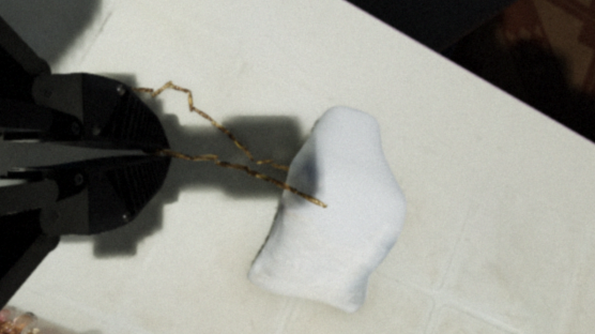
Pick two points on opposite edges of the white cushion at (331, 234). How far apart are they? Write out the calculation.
Physical size ≈ 10.6 cm
Edge pixels: (306, 298), (376, 121)
Apparent size = √((376 - 306)² + (298 - 121)²) = 190 px
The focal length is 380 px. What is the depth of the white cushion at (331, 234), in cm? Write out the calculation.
Depth = focal length · physical size / apparent size = 380 · 10.6 / 190 = 21.2 cm
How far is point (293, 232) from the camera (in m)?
0.192
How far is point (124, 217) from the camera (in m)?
0.140
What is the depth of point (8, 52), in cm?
9.7
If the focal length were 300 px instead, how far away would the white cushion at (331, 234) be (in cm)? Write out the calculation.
Depth = focal length · physical size / apparent size = 300 · 10.6 / 190 = 16.7 cm
